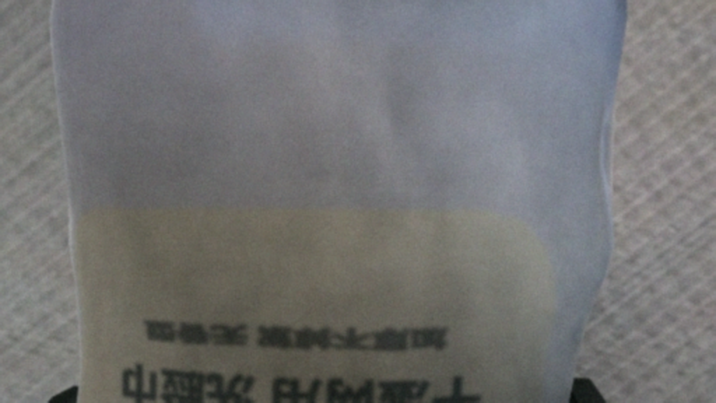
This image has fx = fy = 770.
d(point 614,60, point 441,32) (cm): 2.6
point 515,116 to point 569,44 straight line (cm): 1.2
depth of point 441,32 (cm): 10.2
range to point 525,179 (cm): 10.5
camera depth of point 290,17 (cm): 10.0
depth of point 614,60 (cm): 10.9
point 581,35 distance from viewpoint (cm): 10.5
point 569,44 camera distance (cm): 10.4
